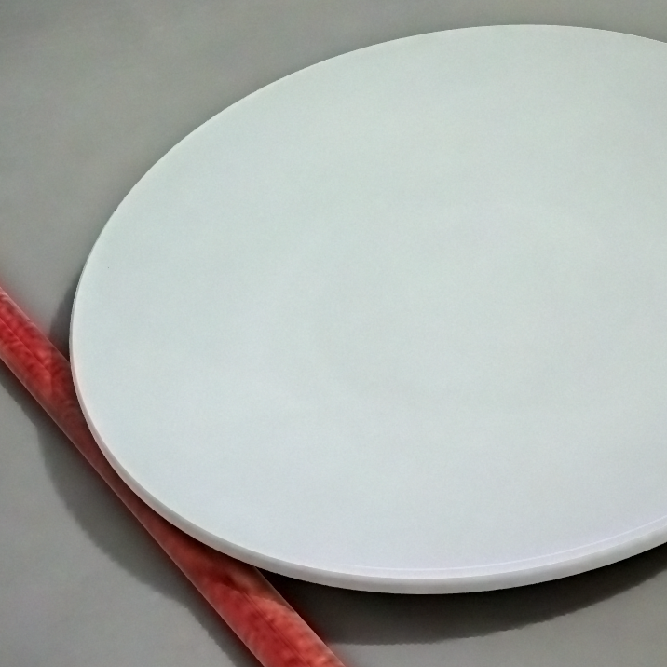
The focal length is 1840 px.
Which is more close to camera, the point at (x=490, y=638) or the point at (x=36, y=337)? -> the point at (x=490, y=638)
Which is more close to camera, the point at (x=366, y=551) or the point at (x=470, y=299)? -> the point at (x=366, y=551)
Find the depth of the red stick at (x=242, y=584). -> 281 mm
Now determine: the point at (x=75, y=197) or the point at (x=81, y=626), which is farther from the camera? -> the point at (x=75, y=197)
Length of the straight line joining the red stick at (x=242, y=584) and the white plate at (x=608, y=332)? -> 77 mm
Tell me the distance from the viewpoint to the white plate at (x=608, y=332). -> 309 mm
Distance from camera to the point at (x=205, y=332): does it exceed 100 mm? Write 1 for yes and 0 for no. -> 1
